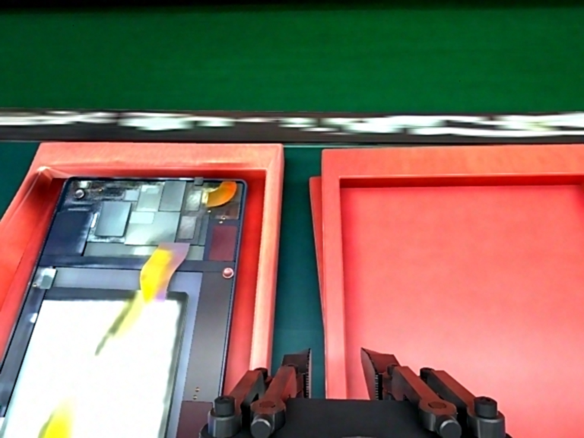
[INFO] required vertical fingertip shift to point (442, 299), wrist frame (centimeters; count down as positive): -2.5
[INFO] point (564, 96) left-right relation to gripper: right
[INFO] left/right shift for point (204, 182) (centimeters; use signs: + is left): 11.1
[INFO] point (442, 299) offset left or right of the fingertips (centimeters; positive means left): -7.5
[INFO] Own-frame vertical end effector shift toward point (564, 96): up
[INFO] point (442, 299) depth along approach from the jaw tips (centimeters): 4.3
